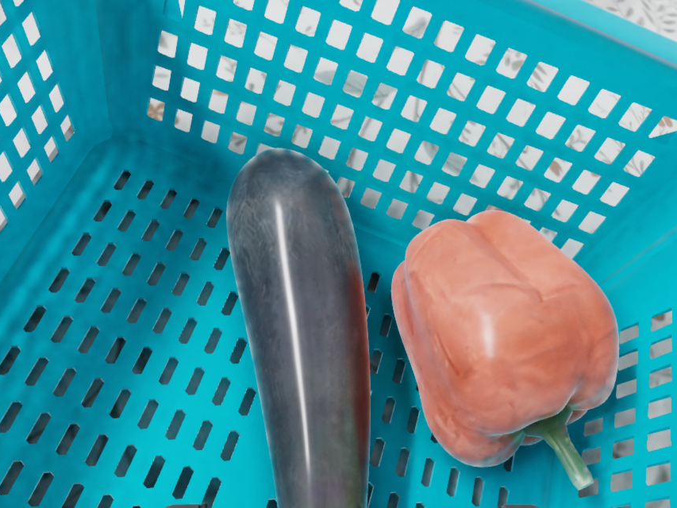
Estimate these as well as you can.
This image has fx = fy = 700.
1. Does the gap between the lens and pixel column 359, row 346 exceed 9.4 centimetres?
Yes.
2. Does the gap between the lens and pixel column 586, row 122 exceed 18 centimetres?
Yes.
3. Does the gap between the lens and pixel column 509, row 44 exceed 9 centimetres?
Yes.
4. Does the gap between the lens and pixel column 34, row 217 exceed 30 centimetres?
No.
